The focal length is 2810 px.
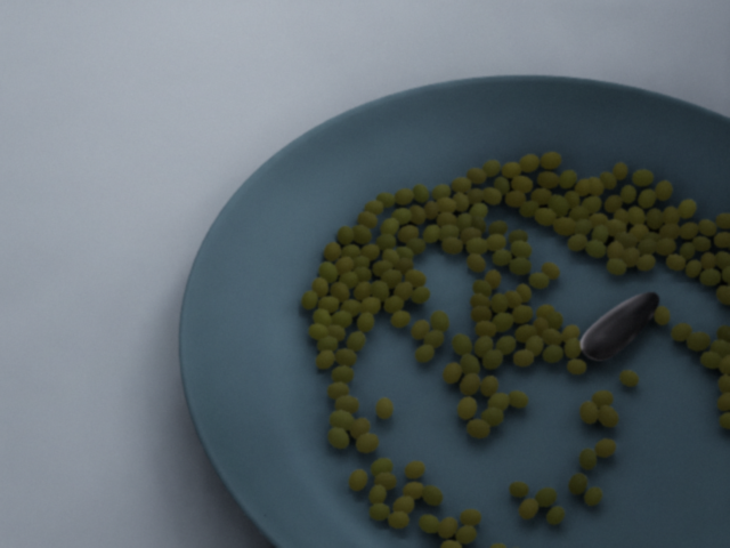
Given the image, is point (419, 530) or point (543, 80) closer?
point (419, 530)

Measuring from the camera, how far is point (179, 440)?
26.25 inches

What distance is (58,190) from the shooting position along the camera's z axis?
71.8 centimetres

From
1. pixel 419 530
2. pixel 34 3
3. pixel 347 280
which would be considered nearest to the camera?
pixel 419 530

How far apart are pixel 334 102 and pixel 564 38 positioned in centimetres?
6.9

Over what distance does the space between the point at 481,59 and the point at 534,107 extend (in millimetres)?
43

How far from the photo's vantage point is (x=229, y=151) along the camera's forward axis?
731 mm

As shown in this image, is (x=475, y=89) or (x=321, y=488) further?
(x=475, y=89)

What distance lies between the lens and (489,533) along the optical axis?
25.53 inches

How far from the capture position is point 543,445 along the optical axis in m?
0.667

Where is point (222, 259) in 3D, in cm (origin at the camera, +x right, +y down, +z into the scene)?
(-3.4, -0.3, 67.9)

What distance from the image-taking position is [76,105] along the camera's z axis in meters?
0.738

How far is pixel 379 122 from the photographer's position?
0.713 metres

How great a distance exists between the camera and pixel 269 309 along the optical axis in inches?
26.80

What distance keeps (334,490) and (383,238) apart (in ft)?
0.256

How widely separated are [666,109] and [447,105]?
56 mm

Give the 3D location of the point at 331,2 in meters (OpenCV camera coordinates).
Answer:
(-0.009, -0.074, 0.772)

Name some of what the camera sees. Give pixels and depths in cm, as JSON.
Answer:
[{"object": "sunflower seed", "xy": [595, 338], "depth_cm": 68.3}]
